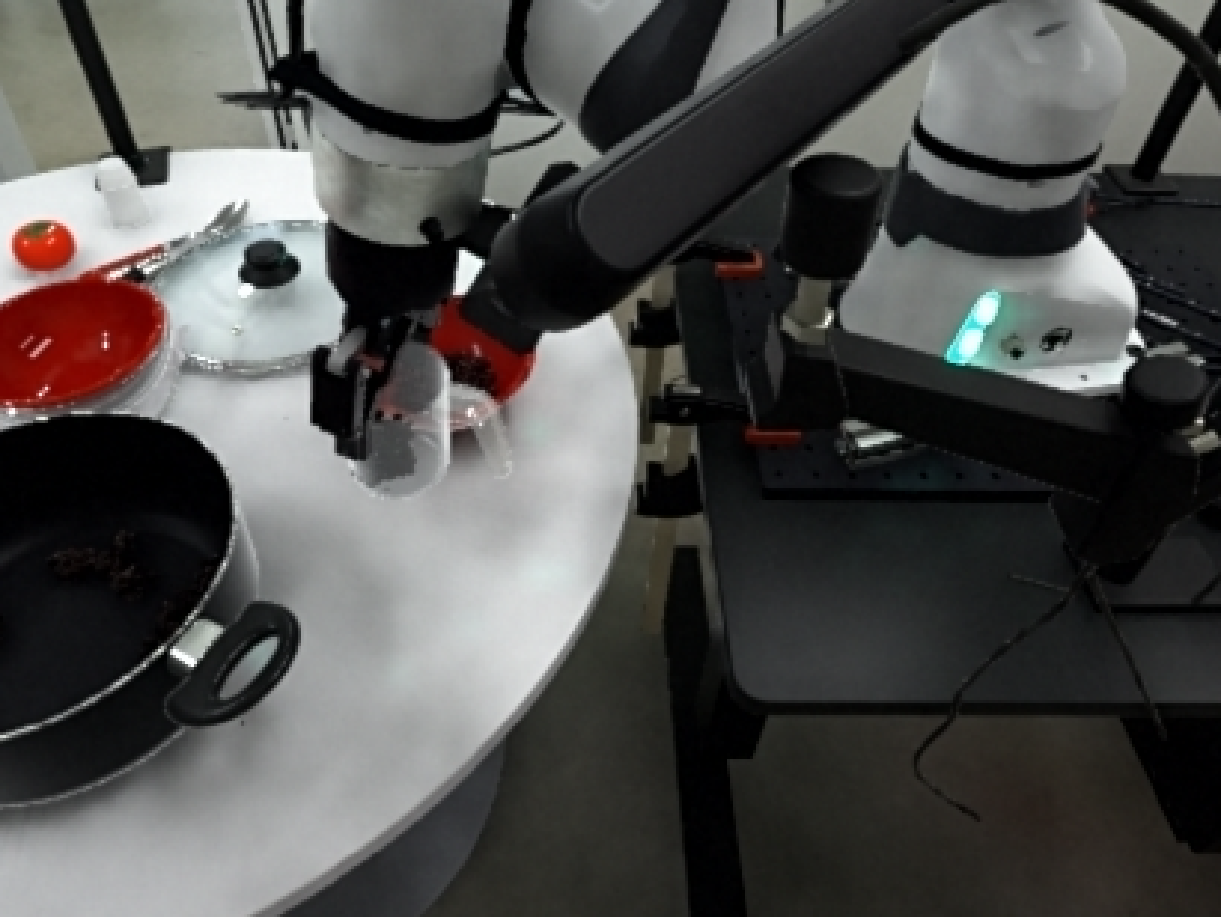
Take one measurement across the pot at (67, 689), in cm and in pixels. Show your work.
Physical span ≈ 25.7 cm
Edges: (31, 419), (51, 800)
Span in pixels = √((51 − 31)² + (800 − 419)²) = 382 px
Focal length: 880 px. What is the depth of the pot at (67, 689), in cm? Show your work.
Depth = focal length × physical span ÷ span in pixels = 880 × 25.7 ÷ 382 = 59.2 cm
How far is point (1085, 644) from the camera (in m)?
0.538
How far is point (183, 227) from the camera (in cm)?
98.6
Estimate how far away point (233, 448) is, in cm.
74.9
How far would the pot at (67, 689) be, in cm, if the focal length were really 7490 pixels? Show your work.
Depth = focal length × physical span ÷ span in pixels = 7490 × 25.7 ÷ 382 = 503.9 cm
